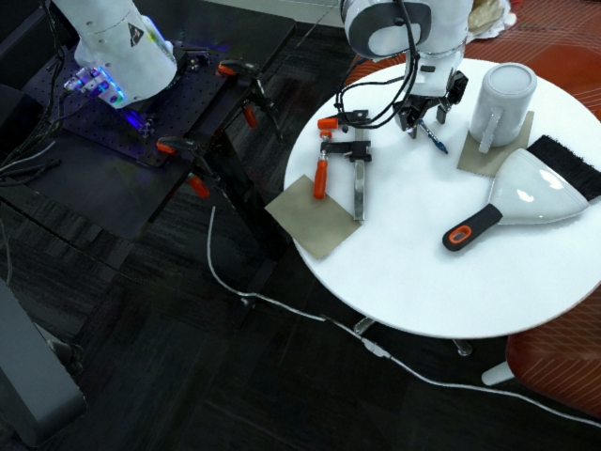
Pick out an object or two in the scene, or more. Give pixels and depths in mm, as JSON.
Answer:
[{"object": "bar clamp", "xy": [361, 153], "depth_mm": 778}, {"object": "crumpled wrapper", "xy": [490, 31], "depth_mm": 1219}, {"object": "white mug", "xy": [510, 101], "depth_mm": 646}, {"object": "brown paper", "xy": [318, 230], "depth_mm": 737}]

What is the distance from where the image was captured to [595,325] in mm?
818

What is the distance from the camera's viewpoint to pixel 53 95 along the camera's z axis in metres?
0.749

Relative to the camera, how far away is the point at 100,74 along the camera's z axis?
754mm

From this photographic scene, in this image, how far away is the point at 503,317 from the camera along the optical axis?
2.005 ft

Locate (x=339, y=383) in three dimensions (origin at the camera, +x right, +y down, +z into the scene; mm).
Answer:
(127, 514, 1289)

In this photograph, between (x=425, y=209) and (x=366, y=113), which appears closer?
(x=425, y=209)

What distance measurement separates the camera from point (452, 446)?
1160mm

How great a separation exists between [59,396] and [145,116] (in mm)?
626

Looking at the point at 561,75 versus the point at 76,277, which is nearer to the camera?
the point at 561,75

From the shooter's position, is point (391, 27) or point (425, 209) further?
point (425, 209)

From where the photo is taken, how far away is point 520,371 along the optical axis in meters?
0.863

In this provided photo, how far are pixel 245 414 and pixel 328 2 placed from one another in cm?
187.5

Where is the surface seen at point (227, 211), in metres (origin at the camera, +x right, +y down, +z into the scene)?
(-0.305, -0.057, 1.664)

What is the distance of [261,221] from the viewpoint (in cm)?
125.6

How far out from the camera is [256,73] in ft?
2.578

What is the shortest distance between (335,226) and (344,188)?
8.5cm

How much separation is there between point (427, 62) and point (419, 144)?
0.212 meters
